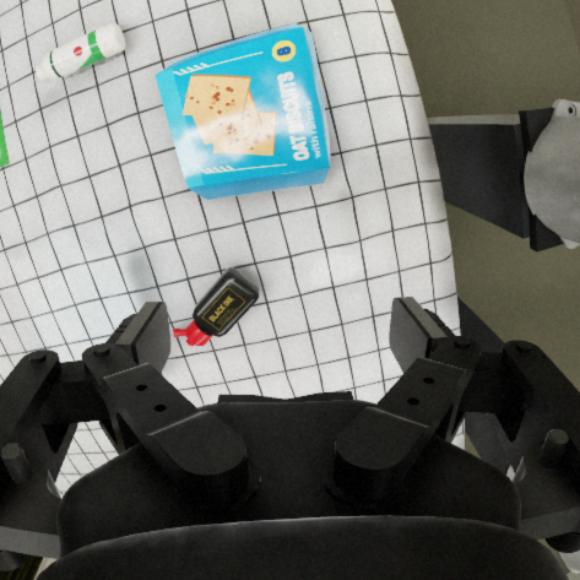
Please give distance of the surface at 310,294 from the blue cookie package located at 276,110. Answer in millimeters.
205 mm
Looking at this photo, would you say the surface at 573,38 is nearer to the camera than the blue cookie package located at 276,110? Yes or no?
No
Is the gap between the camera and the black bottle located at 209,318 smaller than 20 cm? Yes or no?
No
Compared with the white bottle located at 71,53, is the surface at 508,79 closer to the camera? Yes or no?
No
